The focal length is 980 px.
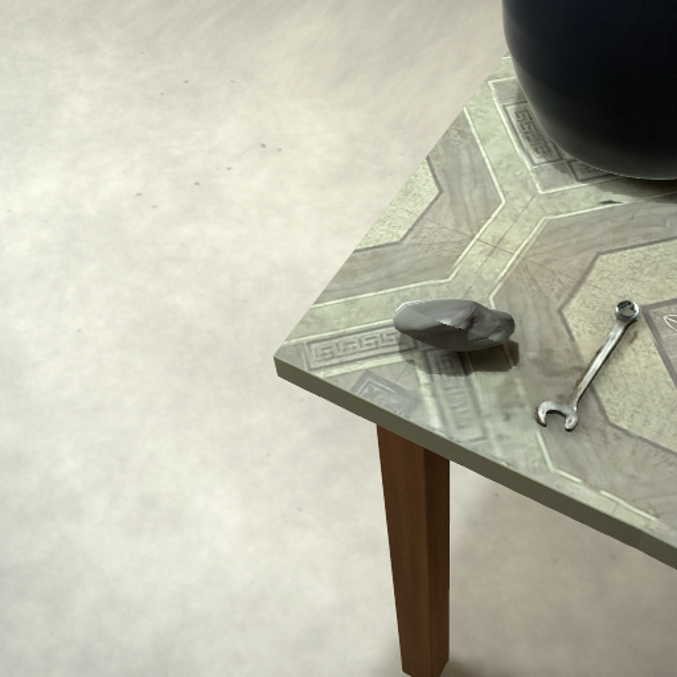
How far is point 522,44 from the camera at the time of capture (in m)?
0.754

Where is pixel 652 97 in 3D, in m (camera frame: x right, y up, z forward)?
(0.228, 0.175, 0.714)

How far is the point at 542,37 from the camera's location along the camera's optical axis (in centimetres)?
72.7

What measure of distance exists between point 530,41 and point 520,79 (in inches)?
2.43

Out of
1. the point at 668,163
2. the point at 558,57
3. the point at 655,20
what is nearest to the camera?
the point at 655,20

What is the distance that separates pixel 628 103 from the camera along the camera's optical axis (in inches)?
28.54

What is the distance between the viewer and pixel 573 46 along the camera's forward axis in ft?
2.335

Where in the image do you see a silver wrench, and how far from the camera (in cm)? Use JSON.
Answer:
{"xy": [591, 372], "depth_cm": 70.5}

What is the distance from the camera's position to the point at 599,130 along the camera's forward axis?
0.761 m

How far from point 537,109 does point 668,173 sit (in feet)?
0.385

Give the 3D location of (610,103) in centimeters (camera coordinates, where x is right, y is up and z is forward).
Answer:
(20.2, 17.4, 73.2)

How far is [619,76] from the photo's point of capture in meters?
0.709

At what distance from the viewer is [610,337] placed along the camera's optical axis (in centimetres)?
72.2

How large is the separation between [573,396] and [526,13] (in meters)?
0.285

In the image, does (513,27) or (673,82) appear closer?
(673,82)

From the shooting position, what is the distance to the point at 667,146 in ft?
2.468

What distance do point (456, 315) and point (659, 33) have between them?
0.239 meters

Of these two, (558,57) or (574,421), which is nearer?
(574,421)
